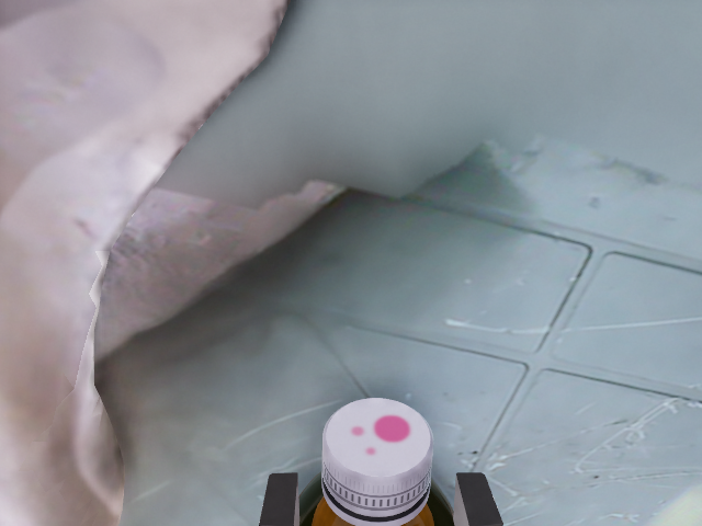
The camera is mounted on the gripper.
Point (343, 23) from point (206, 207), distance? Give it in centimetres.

Around 5.5 cm.

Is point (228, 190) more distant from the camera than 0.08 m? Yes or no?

Yes

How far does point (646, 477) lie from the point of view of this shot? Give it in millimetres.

Approximately 225 mm.

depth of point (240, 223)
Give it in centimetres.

It's 17.1 cm away.

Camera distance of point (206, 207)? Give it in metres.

0.169 m.

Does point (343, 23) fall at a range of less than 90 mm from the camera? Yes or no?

No

